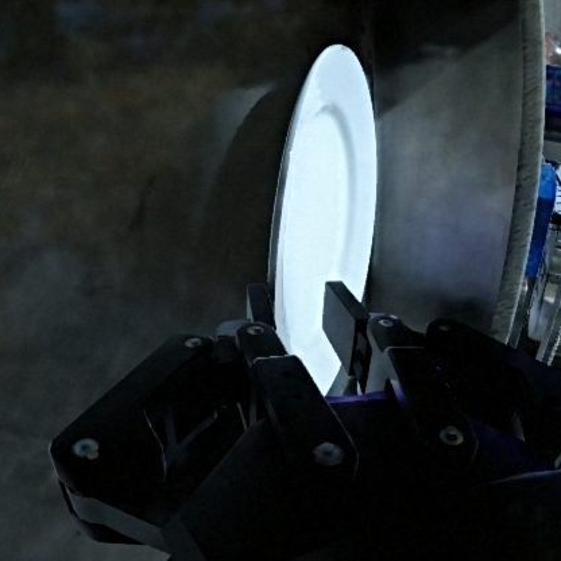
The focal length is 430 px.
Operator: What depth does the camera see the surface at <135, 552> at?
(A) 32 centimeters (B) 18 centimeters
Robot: (B)
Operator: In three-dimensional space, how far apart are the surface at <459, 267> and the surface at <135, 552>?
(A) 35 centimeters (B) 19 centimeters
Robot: (A)
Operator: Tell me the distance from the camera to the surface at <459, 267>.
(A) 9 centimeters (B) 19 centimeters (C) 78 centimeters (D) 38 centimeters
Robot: (D)
